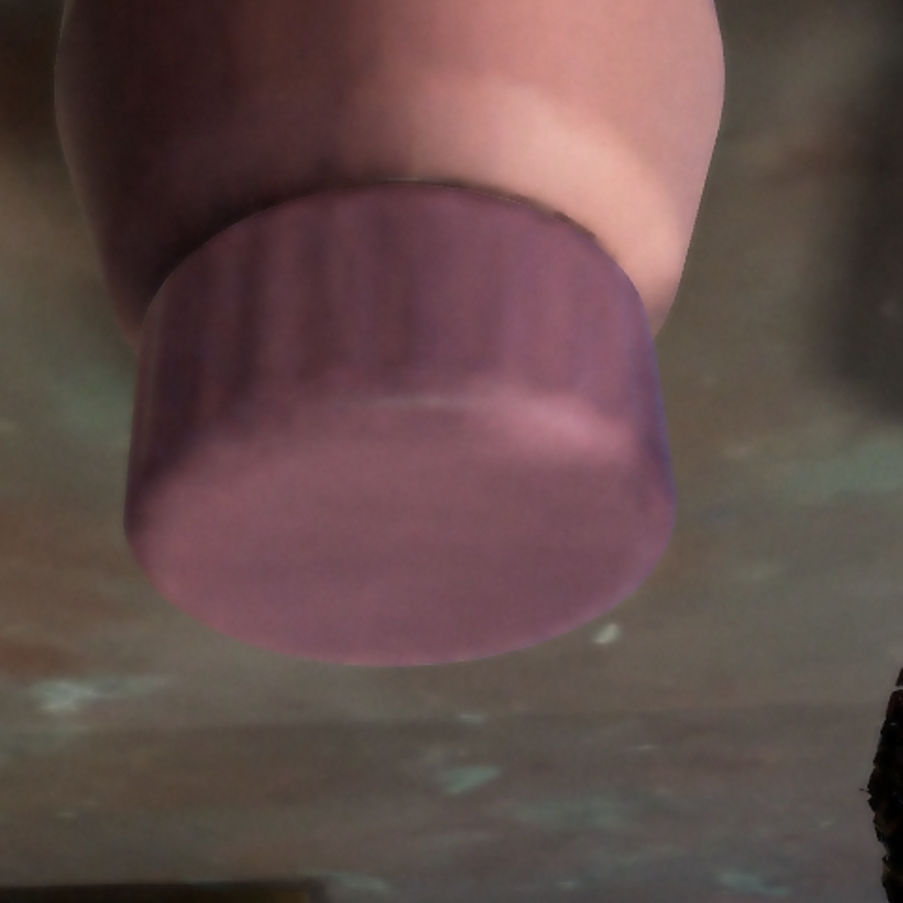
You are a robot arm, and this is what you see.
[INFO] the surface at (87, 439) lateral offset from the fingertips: Left: 10 cm
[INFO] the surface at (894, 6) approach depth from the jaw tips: 25 cm
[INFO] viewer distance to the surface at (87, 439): 49 cm
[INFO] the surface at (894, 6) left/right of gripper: Right
